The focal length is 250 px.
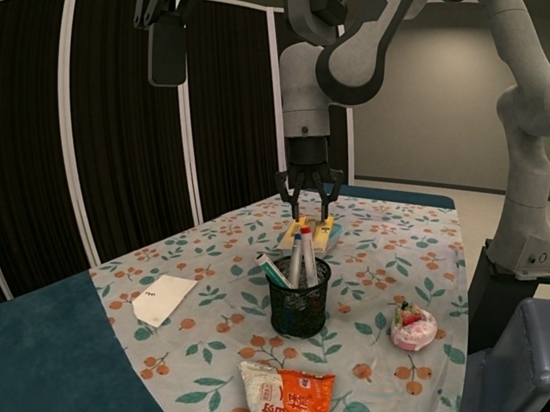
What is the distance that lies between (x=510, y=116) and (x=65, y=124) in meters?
1.266

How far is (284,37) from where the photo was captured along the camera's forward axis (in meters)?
1.148

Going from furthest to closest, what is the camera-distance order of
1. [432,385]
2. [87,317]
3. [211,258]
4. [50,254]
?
[50,254], [211,258], [87,317], [432,385]

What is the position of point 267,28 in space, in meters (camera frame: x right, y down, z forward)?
(-0.027, -0.972, 1.105)

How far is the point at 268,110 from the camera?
123.7 centimetres

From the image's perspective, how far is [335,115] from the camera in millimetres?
1372

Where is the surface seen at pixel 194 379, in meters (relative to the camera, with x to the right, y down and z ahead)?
(-0.099, 0.225, 0.249)

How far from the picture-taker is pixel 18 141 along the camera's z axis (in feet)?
1.602

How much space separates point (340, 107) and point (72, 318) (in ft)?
5.056

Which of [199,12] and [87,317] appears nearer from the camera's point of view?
[87,317]

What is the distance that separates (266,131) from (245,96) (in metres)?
0.222

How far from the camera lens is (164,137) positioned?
927mm

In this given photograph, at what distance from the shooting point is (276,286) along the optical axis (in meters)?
0.296

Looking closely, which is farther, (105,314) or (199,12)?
(199,12)

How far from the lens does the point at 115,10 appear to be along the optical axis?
0.604m

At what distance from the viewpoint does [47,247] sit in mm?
627

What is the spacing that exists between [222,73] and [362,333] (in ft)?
3.771
